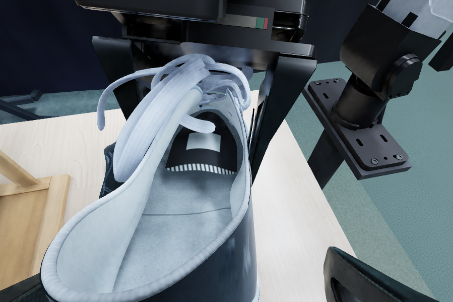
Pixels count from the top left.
hand-cam up/down offset from the tool axis to point (x=360, y=112) (cm): 2 up
lateral gap from the gripper to point (x=351, y=148) (cm): 20 to the right
lateral gap from the gripper to point (x=360, y=112) (cm): 20 to the right
point (x=360, y=112) distance to camera (cm): 33
gripper approach distance point (x=205, y=183) (cm): 7
point (x=351, y=148) approach depth from the fingertips (cm): 25
